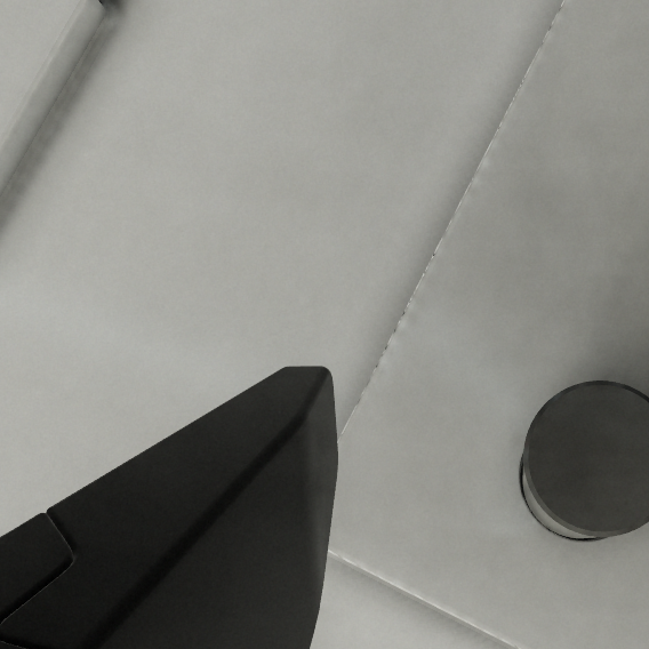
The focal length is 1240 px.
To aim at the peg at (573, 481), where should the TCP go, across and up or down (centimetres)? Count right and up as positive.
(-0.3, -1.4)
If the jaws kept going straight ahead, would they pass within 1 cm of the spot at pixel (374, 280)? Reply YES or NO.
NO
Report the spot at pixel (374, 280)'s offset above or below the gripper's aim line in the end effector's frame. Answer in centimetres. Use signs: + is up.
-1.6
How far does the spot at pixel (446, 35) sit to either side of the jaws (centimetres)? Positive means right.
-1.9
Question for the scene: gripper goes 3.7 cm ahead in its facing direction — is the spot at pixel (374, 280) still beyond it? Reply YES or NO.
YES
